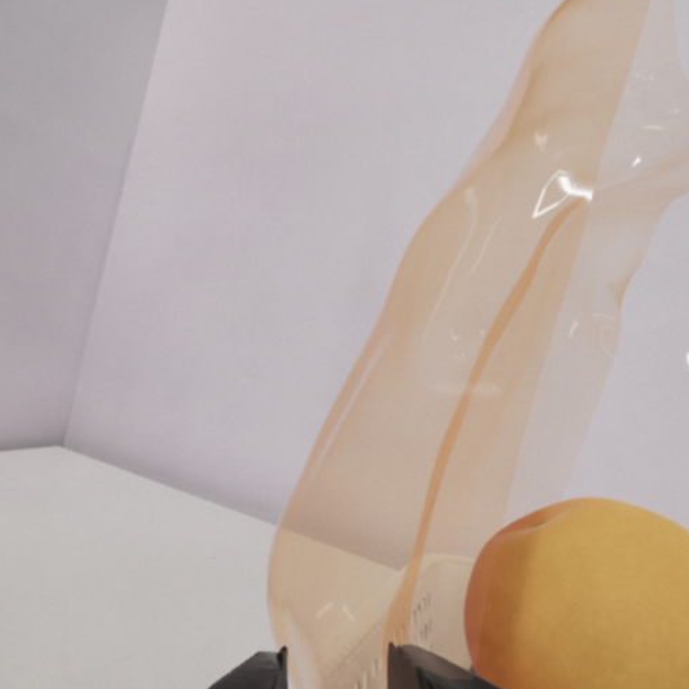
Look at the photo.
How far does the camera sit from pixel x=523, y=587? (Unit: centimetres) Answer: 16.1 cm
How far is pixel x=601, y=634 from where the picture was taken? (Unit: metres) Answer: 0.146 m
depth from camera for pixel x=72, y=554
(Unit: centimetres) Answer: 48.4 cm
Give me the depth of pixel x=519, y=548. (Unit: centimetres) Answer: 17.0 cm
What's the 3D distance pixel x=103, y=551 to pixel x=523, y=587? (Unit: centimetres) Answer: 46.6 cm
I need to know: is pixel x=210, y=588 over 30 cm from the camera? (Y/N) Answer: Y
